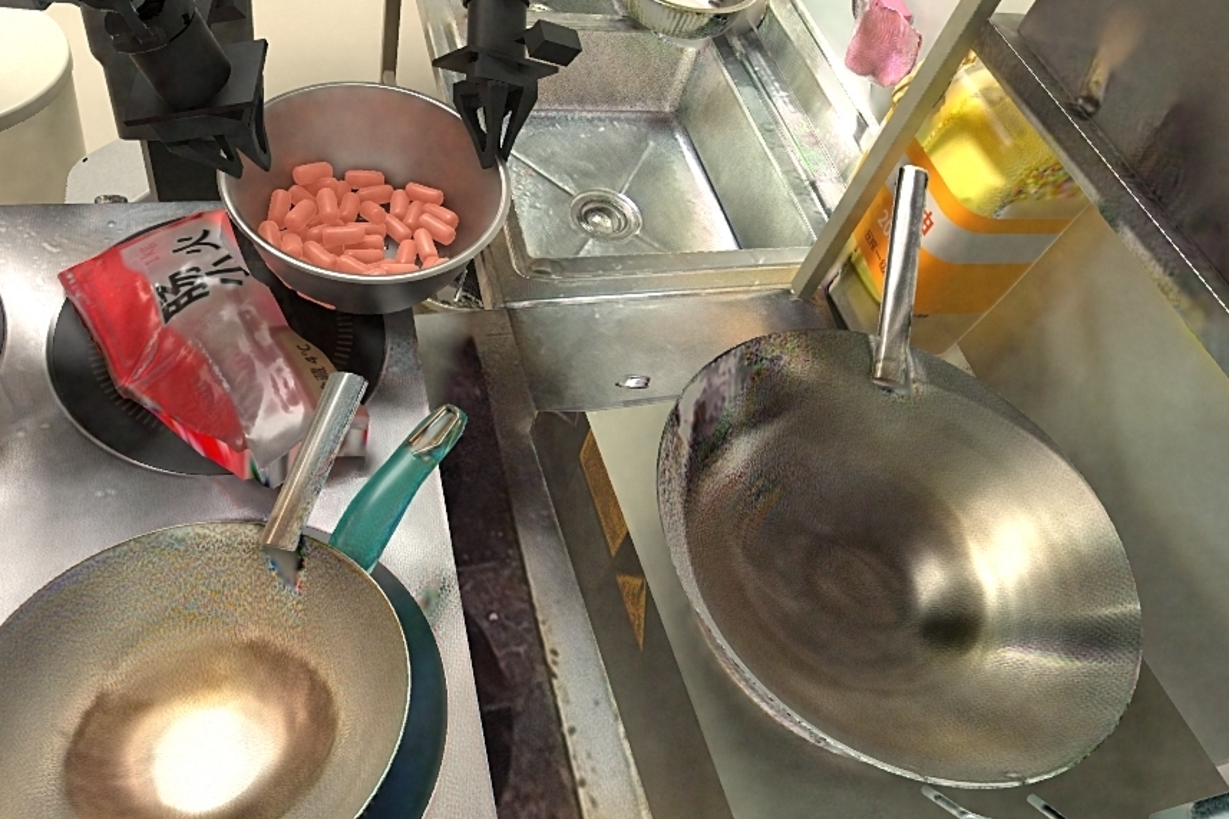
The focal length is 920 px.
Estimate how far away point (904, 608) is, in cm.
79.5
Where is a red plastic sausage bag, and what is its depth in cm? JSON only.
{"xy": [172, 304], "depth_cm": 78.0}
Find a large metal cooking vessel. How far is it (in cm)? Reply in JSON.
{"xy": [934, 551], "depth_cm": 81.8}
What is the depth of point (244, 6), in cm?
73.5
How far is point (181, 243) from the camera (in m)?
0.821
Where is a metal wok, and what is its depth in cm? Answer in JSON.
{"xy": [154, 689], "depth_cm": 58.6}
